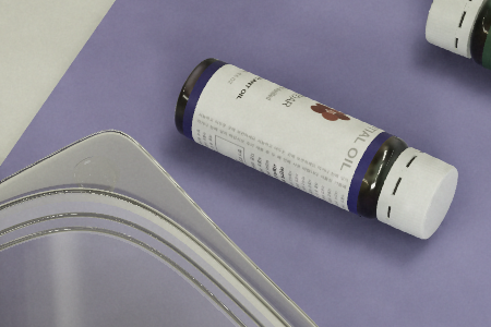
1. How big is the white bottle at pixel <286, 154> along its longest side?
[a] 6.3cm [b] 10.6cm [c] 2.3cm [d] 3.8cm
[a] 6.3cm
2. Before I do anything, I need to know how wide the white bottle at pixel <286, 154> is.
2.3cm
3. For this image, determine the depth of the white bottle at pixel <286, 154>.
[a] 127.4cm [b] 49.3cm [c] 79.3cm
[b] 49.3cm
